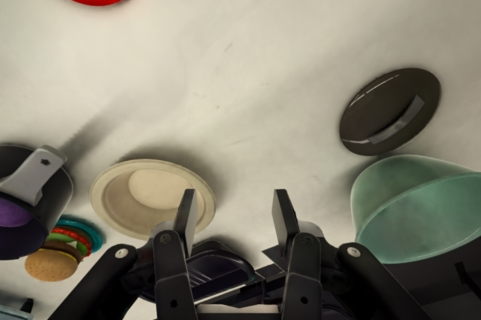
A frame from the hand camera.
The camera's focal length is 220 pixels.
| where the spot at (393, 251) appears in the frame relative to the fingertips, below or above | below |
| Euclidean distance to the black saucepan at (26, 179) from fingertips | 20.4 cm |
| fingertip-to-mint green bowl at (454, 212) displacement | 29.7 cm right, 11.4 cm down, 10.6 cm forward |
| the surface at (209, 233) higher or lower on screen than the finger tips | lower |
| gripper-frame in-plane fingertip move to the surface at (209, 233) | 4.1 cm left, 21.5 cm down |
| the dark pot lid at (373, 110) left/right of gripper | right |
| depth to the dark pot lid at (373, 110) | 24.9 cm |
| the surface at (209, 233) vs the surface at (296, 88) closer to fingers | the surface at (296, 88) |
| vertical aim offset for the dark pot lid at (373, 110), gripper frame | 1.9 cm up |
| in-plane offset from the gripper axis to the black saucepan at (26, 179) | 19.5 cm left, 2.5 cm down |
